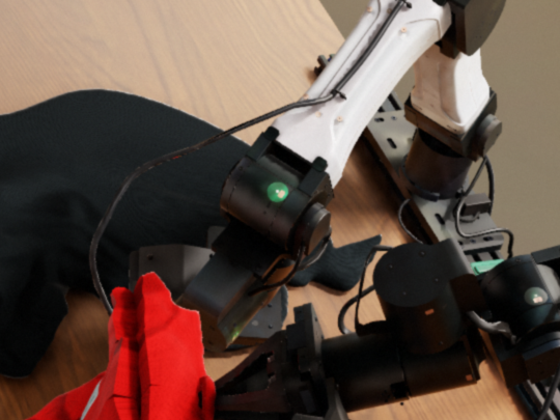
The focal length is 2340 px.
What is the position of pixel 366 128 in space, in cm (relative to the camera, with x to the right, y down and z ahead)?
(8.8, -8.3, 238.7)

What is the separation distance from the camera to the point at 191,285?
6.230 ft

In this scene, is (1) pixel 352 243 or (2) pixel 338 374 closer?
(2) pixel 338 374

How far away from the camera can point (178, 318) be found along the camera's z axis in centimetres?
178.9

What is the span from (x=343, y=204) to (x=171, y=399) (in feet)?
2.14

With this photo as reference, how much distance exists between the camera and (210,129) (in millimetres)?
2329

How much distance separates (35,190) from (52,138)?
0.08 m

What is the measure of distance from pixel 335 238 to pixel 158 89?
0.832 ft

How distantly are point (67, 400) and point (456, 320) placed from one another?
364 mm

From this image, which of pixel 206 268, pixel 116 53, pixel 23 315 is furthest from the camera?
pixel 116 53

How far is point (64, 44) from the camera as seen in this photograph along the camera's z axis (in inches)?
95.08

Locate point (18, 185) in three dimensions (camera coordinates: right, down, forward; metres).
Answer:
(-0.246, -0.023, 2.203)

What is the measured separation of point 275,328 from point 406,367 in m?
0.35

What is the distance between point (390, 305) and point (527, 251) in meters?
1.88

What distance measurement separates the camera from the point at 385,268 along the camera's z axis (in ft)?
5.42

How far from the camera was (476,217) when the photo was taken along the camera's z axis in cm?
231.7

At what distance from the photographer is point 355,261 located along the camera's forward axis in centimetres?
225.0

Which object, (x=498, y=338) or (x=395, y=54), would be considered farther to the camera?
(x=395, y=54)

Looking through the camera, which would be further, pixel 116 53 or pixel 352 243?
pixel 116 53

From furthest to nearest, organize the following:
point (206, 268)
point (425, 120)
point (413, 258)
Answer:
1. point (425, 120)
2. point (206, 268)
3. point (413, 258)

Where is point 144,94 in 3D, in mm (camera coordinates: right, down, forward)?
(-138, -117, 2387)

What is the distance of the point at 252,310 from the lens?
192.8cm

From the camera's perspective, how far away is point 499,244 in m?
2.30
